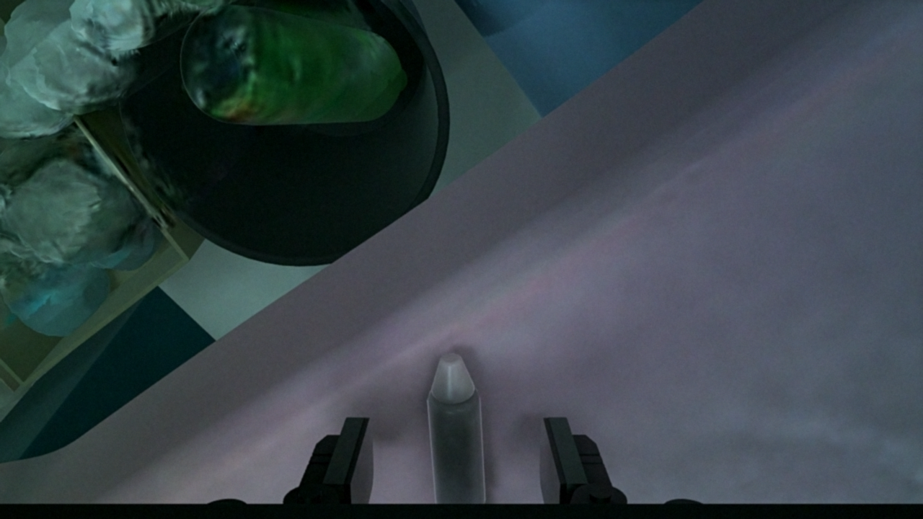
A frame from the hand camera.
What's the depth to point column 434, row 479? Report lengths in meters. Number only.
0.220
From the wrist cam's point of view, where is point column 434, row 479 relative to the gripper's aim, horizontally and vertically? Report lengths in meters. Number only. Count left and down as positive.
+0.007, +0.014
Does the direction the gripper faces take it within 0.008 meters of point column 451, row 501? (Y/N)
N
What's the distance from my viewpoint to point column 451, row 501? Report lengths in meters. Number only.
0.217
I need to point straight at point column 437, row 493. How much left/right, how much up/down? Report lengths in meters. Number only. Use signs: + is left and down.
+0.006, +0.018
